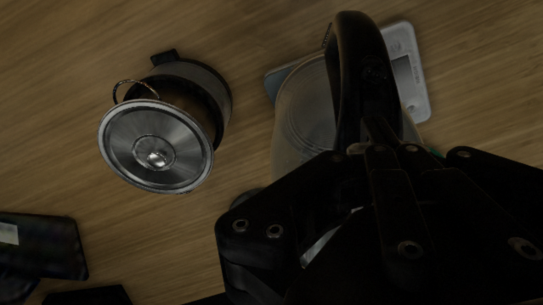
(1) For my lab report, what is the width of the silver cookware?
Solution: 0.119 meters
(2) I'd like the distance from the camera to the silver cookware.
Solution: 0.328 meters
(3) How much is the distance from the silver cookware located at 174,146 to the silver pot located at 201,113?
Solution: 0.049 meters
